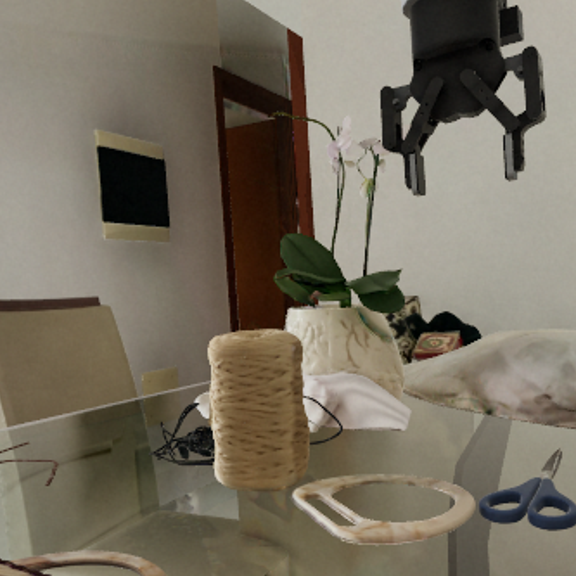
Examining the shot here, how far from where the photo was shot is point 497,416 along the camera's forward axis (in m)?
0.835

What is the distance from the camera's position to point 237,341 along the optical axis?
1.926ft

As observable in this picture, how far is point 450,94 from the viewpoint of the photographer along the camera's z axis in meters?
0.588

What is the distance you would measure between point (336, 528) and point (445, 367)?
55.8cm

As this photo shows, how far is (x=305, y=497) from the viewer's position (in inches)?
21.30

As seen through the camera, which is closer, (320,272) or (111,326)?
(320,272)

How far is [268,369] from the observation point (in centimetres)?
57.2

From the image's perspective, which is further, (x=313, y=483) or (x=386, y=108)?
(x=386, y=108)

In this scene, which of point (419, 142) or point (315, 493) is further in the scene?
point (419, 142)

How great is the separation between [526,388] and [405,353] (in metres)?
0.729

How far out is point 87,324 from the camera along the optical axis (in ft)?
4.834

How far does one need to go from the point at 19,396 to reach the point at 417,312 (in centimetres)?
95.3

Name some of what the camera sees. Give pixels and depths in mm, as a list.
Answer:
- plastic bag (507, 372): 836 mm
- potted orchid (326, 350): 884 mm
- marbled ring handle (410, 531): 437 mm

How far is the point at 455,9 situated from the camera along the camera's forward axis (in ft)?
1.837

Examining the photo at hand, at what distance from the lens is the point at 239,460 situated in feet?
1.887

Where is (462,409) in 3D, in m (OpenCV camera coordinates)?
(0.246, 0.173, 0.890)

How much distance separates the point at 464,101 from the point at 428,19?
0.076 metres

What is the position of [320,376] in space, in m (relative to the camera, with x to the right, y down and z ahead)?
(0.046, 0.127, 0.880)
